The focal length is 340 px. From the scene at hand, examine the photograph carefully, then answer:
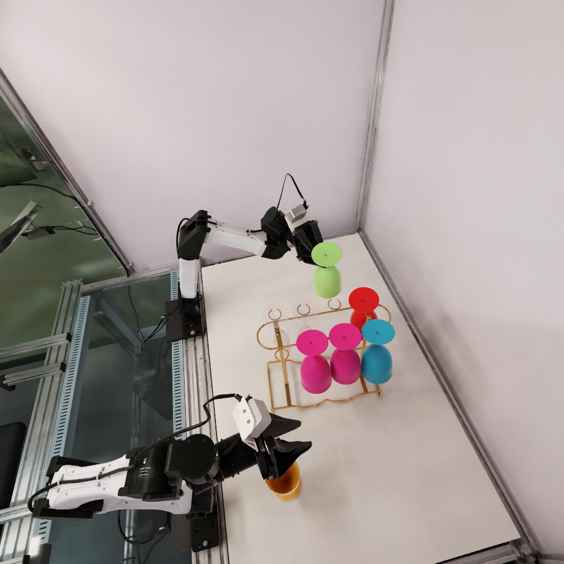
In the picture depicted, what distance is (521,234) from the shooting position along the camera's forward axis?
2.179ft

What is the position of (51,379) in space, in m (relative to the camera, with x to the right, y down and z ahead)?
(-0.807, 0.342, 1.179)

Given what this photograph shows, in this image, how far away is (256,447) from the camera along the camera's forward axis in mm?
508

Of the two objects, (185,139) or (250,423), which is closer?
(250,423)

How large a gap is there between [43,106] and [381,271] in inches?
48.87

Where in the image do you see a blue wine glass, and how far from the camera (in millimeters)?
(379, 370), 841 millimeters

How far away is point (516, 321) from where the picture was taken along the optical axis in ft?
2.40

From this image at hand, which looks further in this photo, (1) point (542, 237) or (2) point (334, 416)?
(2) point (334, 416)

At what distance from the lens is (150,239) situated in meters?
1.36

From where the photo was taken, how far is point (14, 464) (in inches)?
53.66

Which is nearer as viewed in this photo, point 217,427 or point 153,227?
point 217,427

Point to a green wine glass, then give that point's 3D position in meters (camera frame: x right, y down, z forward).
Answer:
(327, 253), at (0.115, -0.072, 0.855)

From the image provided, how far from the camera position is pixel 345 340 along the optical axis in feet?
2.59

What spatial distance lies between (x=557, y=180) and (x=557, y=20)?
0.771ft

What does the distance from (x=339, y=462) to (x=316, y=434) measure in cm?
9.5

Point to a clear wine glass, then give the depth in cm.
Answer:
(305, 308), 86.7 cm

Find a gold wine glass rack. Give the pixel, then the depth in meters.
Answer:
(278, 335), 0.823 meters

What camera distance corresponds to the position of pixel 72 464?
2.068 feet

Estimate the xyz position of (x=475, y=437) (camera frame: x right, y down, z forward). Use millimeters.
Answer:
(559, 451, 975)

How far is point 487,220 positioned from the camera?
75.1 centimetres

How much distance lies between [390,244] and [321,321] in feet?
1.33

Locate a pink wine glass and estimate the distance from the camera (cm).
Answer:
(313, 370), 82.8 cm
